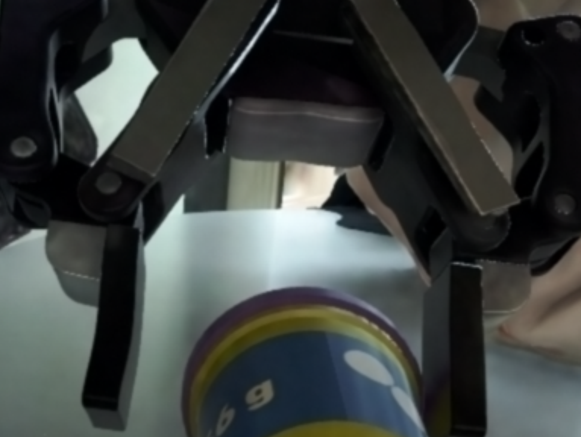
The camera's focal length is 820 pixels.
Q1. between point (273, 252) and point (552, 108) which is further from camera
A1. Point (273, 252) lies farther out.

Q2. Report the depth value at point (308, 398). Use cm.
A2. Estimated at 13.1 centimetres.

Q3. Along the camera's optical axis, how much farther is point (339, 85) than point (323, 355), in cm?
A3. The gap is 4.3 centimetres.

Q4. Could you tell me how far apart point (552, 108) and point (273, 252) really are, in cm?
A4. Close to 34.2 centimetres.

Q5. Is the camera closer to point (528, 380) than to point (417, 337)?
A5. Yes.

